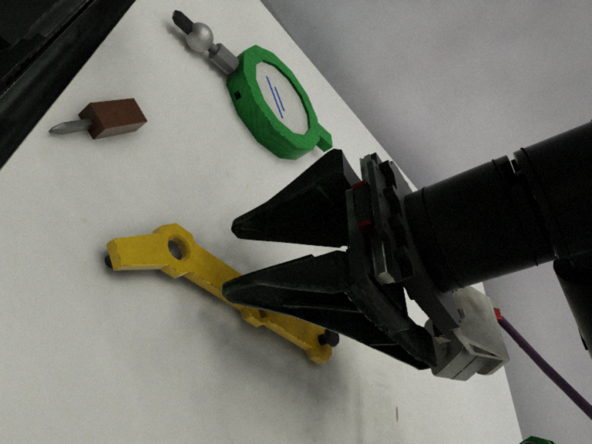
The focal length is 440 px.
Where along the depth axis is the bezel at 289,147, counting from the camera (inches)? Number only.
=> 15.4
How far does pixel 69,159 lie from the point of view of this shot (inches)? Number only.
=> 9.1
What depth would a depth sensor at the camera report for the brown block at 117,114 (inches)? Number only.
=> 9.9
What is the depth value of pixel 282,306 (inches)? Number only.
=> 9.6
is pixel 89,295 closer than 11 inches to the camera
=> yes
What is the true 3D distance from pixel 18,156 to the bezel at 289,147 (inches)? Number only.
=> 8.8
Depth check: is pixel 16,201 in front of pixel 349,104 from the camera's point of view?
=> yes
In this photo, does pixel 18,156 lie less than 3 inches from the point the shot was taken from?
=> no
